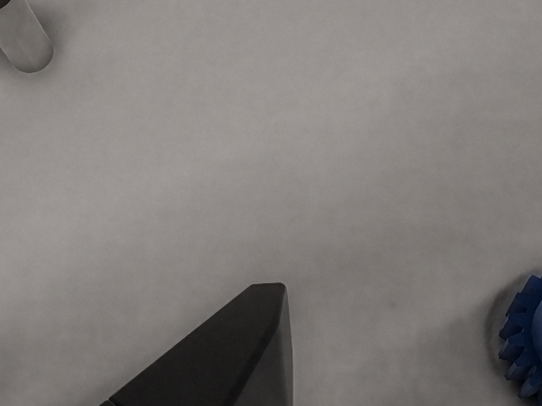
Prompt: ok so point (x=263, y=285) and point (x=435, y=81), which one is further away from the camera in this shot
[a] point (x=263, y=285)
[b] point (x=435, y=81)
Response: b

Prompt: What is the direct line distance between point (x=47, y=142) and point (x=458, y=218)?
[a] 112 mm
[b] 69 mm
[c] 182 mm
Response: b

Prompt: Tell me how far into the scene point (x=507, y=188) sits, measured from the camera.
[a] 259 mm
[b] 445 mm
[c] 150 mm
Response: c

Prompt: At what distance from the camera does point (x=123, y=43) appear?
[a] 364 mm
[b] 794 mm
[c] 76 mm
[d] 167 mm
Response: d

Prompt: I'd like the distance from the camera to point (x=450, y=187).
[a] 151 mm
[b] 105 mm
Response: a

